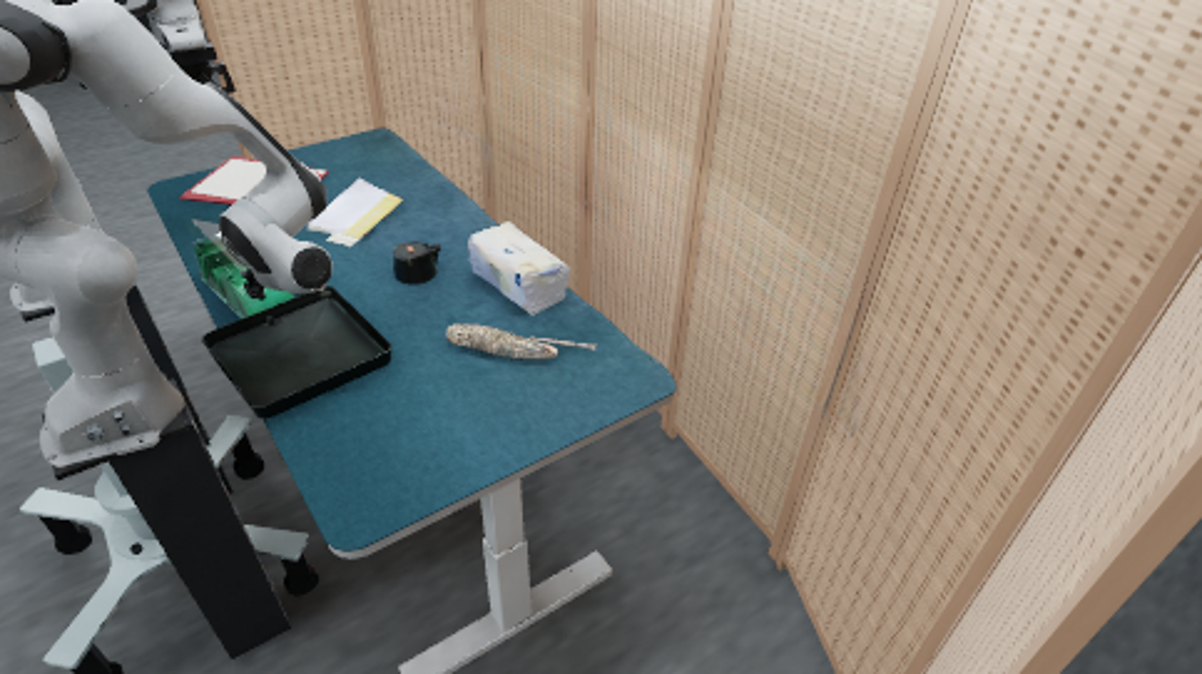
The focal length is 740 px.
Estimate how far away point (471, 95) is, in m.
2.46
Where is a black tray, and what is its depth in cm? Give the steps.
Pixel: (309, 341)
Endpoints: (229, 379), (365, 318)
Apparent size = √((365 − 229)² + (379 − 318)²) = 149 px
Real size ≈ 27.6 cm
Depth = focal length × real size ÷ apparent size = 740 × 27.6 ÷ 149 = 137.1 cm
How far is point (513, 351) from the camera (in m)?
1.43
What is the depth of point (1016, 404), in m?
1.03
